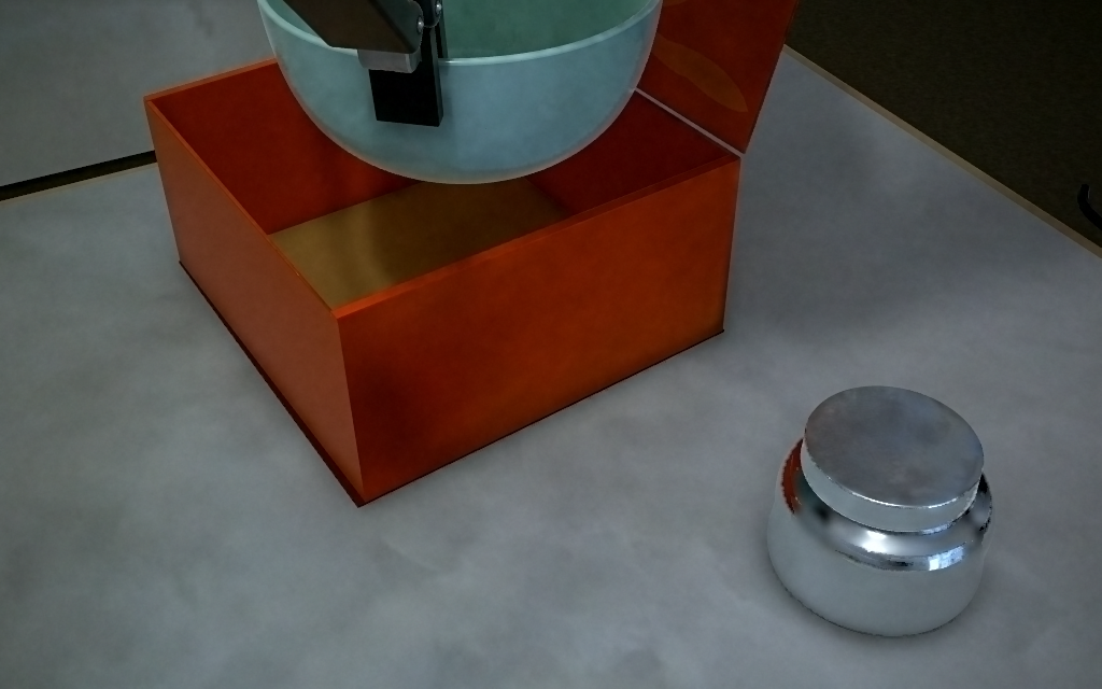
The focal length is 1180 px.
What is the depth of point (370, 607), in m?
0.453
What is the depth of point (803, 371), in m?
0.556
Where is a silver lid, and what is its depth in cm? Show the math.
Pixel: (890, 482)
Edges: (804, 436), (979, 480)
Size in pixels = √((979 − 804)² + (480 − 436)²) = 180 px
Physical size ≈ 6.2 cm
Distance = focal length × physical size ÷ size in pixels = 1180 × 6.2 ÷ 180 = 40.6 cm
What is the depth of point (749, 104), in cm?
50.7
